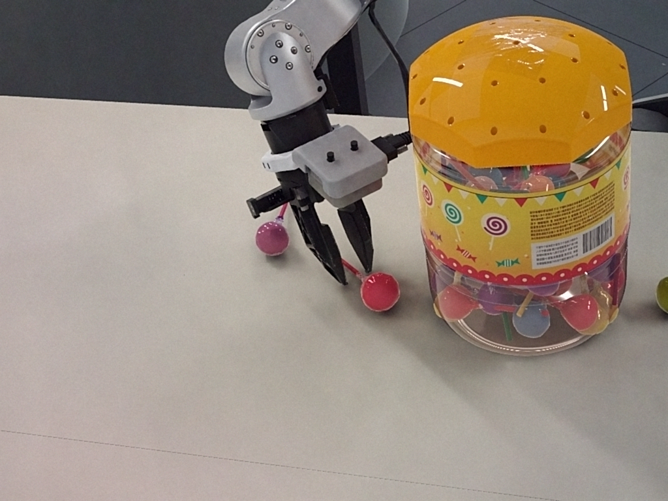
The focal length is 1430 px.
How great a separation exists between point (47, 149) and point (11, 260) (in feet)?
0.517

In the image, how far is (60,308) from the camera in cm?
111.7

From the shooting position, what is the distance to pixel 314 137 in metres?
1.049

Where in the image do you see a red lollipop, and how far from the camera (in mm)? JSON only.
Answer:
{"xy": [378, 289], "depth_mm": 1053}

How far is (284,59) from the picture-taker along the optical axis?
1028mm

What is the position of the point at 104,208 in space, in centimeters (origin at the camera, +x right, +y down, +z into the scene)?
(-19.5, -3.6, 121.3)

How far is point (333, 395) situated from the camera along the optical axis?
100.7cm

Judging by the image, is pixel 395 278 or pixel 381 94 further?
pixel 381 94

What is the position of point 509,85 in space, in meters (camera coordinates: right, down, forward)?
(0.110, -0.103, 0.893)

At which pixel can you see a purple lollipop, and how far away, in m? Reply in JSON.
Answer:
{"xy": [276, 235], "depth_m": 1.120}

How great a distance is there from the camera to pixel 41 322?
1107 mm

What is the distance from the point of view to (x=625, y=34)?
281.5 cm

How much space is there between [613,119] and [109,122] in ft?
1.857

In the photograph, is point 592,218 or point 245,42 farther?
point 245,42

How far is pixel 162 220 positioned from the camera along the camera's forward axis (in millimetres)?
1190

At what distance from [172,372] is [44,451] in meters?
0.109

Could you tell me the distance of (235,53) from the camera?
1.035m

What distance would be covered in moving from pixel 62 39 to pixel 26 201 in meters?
1.290

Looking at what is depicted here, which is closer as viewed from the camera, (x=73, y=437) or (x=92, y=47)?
(x=73, y=437)
